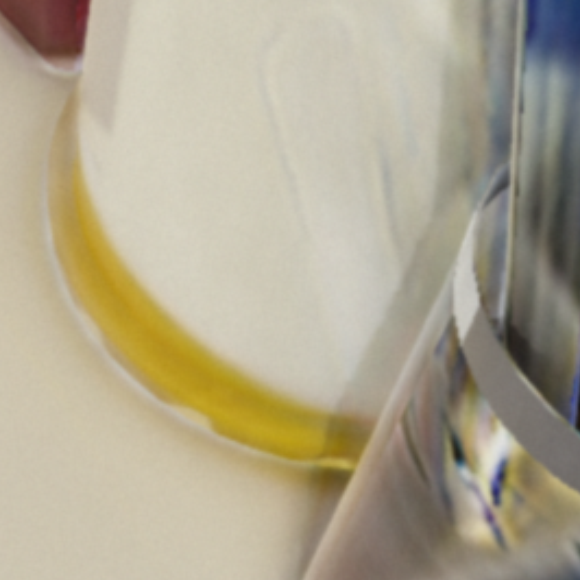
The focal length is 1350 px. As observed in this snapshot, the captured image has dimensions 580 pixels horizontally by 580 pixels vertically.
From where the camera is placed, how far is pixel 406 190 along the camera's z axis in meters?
0.18

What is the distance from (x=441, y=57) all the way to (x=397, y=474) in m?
0.05

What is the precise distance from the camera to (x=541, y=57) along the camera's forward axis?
12.5 centimetres

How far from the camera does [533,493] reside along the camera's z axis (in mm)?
148

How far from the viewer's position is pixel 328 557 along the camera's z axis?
19.6cm

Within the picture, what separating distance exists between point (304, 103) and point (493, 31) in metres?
0.03

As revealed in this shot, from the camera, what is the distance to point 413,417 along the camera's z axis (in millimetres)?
166

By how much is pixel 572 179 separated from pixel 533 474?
0.111 ft

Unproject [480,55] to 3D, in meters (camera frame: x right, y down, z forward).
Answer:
(0.022, -0.027, 0.159)

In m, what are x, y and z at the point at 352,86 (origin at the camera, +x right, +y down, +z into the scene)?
(0.008, -0.025, 0.168)

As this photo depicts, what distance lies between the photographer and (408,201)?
18.0cm

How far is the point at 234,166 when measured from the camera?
18.9 cm

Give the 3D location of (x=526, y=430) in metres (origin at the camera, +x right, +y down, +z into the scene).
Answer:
(0.025, 0.015, 0.145)

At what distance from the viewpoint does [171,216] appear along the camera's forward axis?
20.7 centimetres

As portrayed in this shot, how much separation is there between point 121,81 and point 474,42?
65 millimetres

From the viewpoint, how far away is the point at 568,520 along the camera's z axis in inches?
5.79
